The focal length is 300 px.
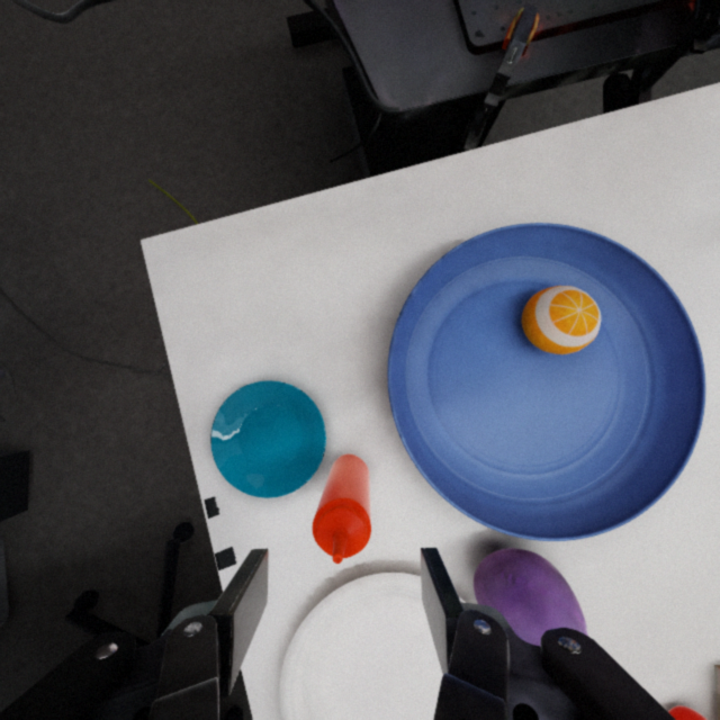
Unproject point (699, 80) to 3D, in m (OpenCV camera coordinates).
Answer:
(1.268, -1.045, 1.125)

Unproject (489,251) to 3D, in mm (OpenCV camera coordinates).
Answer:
(114, -95, 264)

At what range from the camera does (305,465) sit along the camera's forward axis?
0.850ft

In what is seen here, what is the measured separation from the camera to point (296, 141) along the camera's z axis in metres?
1.100

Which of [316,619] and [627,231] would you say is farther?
[627,231]

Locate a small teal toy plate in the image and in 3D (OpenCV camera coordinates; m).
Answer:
[259,431], at (-0.089, 0.063, 0.266)

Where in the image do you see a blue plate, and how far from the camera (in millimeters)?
(622,423), 264 millimeters

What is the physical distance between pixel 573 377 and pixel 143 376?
1.213 m

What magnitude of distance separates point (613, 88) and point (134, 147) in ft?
4.630

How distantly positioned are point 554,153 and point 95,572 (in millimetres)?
1556

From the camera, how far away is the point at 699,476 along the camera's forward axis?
10.53 inches

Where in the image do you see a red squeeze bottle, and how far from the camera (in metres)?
[347, 491], 0.189 metres

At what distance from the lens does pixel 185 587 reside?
990 mm

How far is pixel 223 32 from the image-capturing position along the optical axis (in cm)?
112.9

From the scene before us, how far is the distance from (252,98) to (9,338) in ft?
3.976

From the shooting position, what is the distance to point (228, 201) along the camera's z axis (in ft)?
3.552

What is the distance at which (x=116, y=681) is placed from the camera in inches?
2.77

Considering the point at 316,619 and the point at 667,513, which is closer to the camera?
the point at 316,619

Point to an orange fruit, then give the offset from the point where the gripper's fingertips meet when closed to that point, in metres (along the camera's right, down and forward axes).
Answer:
[566,330], offset (0.165, -0.108, 0.104)

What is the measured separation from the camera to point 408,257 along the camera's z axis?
28.0 cm
